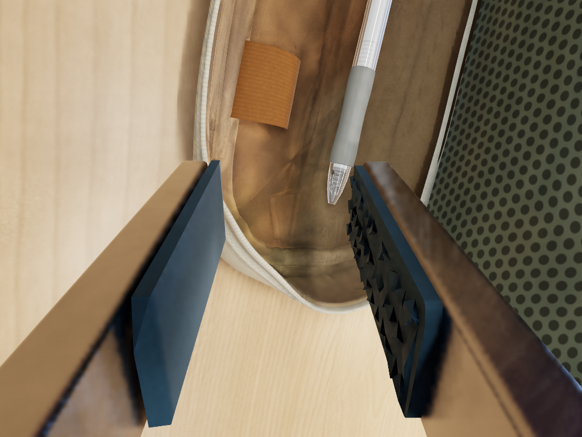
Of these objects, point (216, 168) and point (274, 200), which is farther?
point (274, 200)

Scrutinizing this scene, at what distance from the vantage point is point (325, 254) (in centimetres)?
18.8

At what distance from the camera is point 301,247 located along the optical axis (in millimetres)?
182

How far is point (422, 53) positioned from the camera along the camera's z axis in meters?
0.194

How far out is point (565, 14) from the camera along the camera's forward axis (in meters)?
0.126

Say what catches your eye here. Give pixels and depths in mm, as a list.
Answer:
- clear grey pen (356,115): 171 mm

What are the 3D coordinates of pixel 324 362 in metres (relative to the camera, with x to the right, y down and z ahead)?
(0.018, 0.076, 0.213)

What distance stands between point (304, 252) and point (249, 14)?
97 mm

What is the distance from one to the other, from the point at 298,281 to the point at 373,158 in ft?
0.234

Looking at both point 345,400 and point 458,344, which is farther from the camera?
point 345,400

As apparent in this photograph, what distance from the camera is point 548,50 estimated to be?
0.426ft

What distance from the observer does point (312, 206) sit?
0.181 m

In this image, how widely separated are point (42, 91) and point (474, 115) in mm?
151

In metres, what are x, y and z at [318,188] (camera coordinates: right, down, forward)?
(0.012, -0.014, 0.180)

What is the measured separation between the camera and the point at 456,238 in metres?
0.157

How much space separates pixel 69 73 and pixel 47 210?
0.040 metres

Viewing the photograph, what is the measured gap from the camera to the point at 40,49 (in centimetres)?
11.0

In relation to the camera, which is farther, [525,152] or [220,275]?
[220,275]
